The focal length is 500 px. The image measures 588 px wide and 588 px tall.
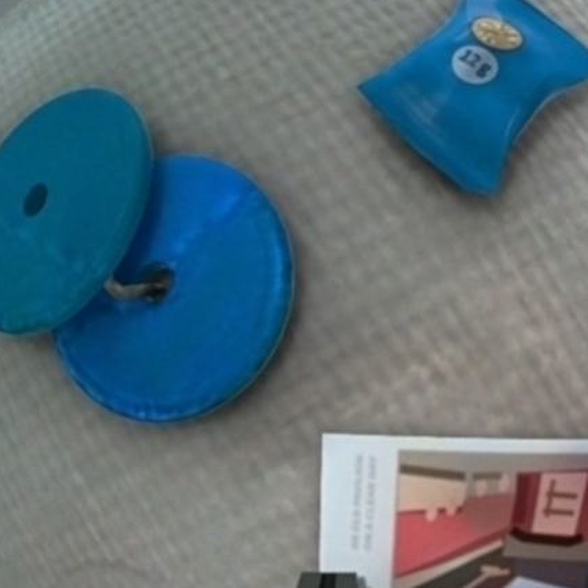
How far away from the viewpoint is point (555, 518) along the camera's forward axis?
161 millimetres

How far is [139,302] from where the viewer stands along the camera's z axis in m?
0.19

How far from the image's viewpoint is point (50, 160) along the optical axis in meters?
0.21

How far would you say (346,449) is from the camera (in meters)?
0.18

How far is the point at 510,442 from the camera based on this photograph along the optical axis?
0.17m

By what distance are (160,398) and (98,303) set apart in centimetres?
4.9

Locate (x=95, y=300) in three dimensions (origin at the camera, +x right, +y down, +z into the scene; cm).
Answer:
(-8.3, 0.1, 19.8)

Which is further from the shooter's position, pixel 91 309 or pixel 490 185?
pixel 91 309

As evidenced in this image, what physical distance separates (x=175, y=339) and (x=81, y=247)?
0.05 metres

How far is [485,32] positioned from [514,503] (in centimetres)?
18.8

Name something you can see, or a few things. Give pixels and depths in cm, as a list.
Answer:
- teal disc [70,154]: 20.3 cm
- postcard [446,563]: 16.5 cm
- blue snack packet [495,54]: 17.0 cm

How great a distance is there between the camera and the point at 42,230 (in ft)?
0.65

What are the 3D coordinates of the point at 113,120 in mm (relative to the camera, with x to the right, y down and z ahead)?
(-78, -77, 199)

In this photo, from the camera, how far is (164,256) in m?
0.20

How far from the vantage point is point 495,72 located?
16.9 centimetres

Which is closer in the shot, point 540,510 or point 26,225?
point 540,510

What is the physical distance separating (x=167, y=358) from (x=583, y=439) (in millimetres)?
166
